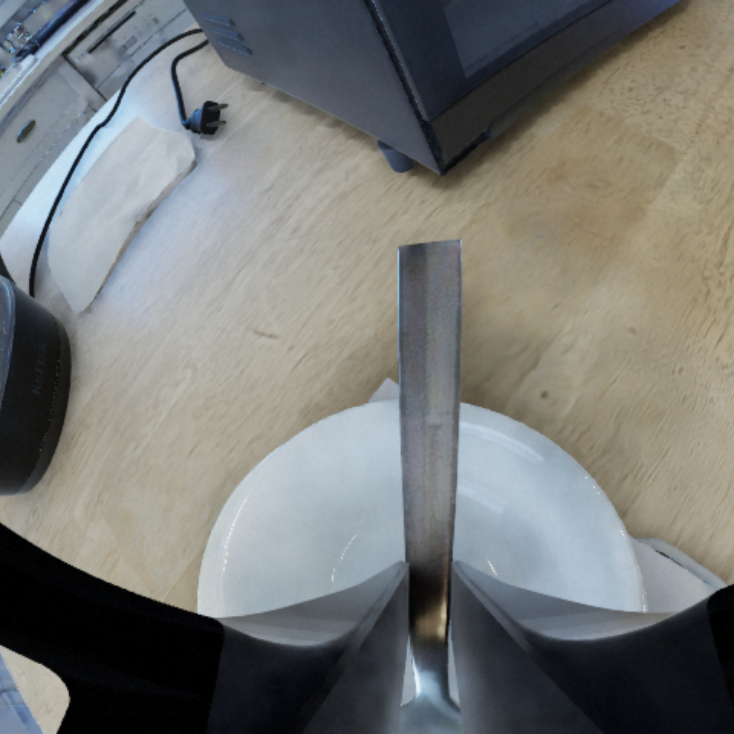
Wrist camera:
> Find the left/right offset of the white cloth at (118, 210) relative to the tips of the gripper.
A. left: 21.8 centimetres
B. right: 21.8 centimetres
A.
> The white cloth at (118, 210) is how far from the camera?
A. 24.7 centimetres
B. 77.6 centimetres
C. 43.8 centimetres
A.
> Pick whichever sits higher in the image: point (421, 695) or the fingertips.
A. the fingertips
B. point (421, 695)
A.
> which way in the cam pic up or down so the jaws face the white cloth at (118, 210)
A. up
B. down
A.
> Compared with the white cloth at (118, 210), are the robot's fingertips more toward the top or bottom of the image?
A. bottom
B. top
A.
